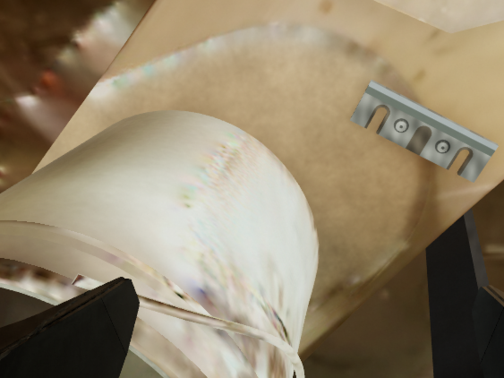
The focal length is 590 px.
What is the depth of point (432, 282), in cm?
62.1
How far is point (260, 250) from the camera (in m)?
0.287
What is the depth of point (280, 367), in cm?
26.6
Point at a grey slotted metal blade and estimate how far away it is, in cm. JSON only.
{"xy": [412, 124], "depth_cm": 34.9}
